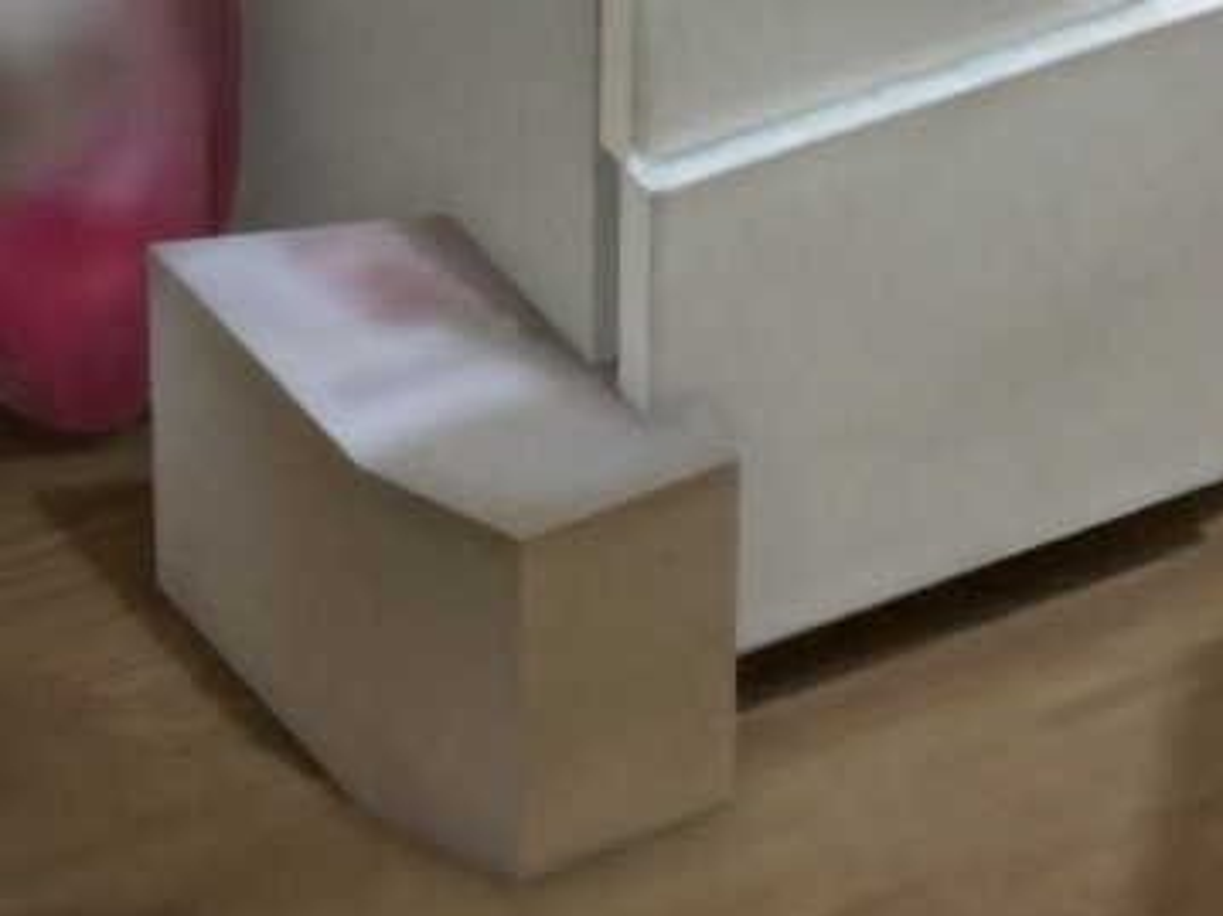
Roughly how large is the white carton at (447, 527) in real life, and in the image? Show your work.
True size ~ 18.8 cm
Endpoints: (438, 215), (457, 854)
Apparent size = sqrt((457 - 438)**2 + (854 - 215)**2) = 639 px
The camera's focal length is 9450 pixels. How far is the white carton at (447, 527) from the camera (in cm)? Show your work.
Distance = focal length * true size / apparent size = 9450 * 18.8 / 639 = 278.0 cm
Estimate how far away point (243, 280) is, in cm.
274.3
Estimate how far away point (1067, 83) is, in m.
2.721
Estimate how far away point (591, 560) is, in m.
2.684
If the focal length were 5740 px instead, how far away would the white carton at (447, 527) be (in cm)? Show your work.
Distance = focal length * true size / apparent size = 5740 * 18.8 / 639 = 168.9 cm
